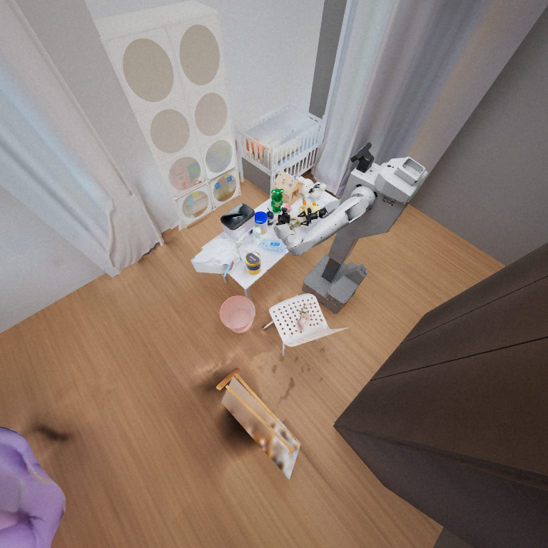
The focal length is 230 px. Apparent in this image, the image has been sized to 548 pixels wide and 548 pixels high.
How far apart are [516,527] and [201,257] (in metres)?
1.966

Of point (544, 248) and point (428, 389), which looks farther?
point (544, 248)

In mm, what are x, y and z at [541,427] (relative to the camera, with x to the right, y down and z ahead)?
(665, 382, 583)

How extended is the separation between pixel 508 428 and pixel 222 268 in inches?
69.35

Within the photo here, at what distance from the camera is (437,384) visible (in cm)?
116.2

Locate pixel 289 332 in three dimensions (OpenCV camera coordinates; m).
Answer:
(0.135, 0.513, 2.071)

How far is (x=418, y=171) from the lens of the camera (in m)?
1.336

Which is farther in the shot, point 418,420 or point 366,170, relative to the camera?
point 366,170

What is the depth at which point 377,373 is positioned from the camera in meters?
2.188

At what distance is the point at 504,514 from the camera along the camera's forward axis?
2.252ft

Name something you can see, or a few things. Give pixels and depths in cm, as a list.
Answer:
- container (240, 237): 201.6 cm
- white rabbit plush toy (317, 189): 242.3 cm
- bin (242, 319): 251.1 cm
- white perforated chair (297, 335): 205.5 cm

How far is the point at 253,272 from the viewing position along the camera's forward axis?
198.1cm

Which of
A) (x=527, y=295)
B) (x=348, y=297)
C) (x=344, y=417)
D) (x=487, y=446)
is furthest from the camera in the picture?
(x=348, y=297)

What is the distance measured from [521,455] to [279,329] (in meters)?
1.610

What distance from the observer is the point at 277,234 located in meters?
1.743

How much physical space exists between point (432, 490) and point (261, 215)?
6.580ft

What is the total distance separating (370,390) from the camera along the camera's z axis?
1947mm

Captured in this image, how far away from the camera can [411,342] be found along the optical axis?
2122 millimetres
